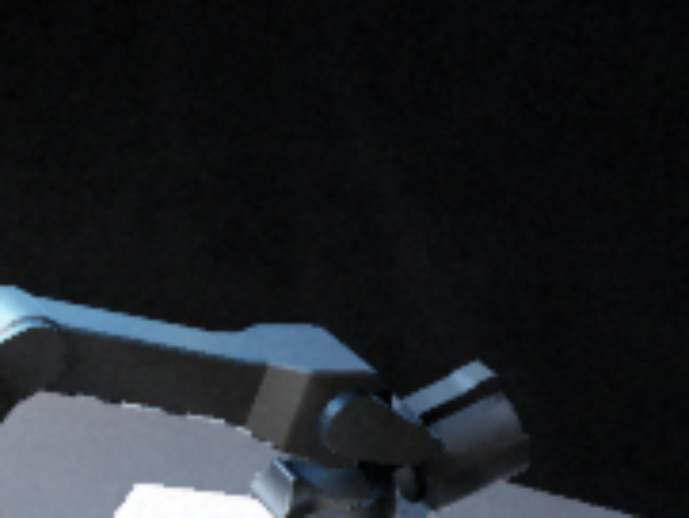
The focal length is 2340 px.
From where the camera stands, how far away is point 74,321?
111.8cm

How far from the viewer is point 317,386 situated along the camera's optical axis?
1.181 m

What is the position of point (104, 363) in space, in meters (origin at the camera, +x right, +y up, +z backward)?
(-0.116, -0.051, -1.125)

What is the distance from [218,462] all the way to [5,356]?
66.2 centimetres

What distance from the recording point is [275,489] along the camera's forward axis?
1227mm

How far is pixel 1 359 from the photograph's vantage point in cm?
108.9

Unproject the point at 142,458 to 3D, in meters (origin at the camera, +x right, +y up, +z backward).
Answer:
(-0.151, -0.150, -1.750)

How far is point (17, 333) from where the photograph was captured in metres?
1.087

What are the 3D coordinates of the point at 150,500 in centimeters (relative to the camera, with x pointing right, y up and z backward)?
(-14.0, -17.5, -168.7)

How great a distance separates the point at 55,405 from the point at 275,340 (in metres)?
0.655

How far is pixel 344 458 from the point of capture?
120.8 centimetres

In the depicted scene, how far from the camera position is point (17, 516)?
5.546ft

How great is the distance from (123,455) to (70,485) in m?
0.053

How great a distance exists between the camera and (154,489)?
1.700m

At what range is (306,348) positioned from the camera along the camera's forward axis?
120.4cm
